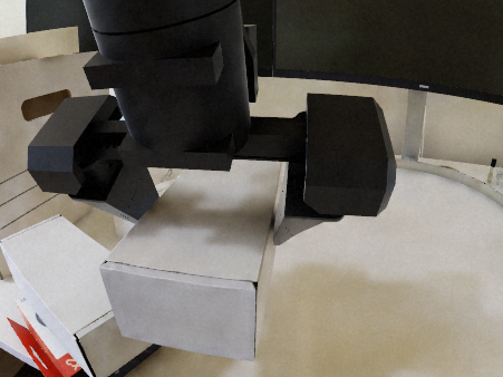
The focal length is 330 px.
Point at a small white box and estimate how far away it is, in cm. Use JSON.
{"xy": [195, 282], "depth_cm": 13.9}
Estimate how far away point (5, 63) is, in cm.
35.3
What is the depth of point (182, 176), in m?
0.250
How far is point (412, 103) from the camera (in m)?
0.665
